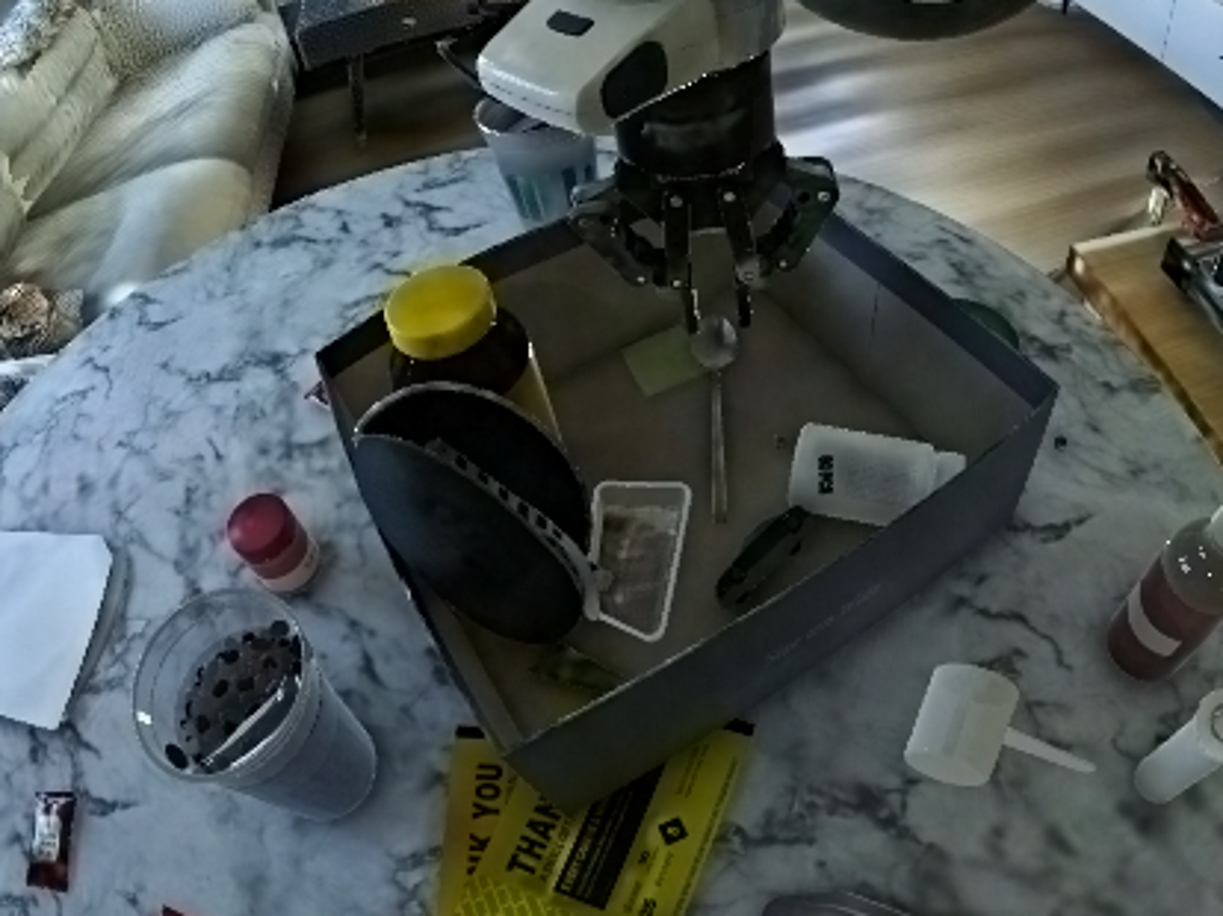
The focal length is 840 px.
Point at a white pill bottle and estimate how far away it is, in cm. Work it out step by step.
Location: (884, 483)
Edges: (854, 519), (870, 434)
Span in the image = sqrt((870 - 854)**2 + (519 - 434)**2) = 86 px
Actual span ~ 4.8 cm
Depth = focal length * actual span / span in the image = 840 * 4.8 / 86 = 46.9 cm
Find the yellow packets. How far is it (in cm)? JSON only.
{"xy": [533, 852], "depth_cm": 35.4}
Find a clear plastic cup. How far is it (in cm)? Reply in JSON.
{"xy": [299, 728], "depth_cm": 30.7}
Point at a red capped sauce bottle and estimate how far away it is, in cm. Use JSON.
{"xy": [1194, 607], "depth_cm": 31.9}
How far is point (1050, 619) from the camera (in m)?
0.42
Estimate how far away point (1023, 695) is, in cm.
38.8
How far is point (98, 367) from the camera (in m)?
0.64
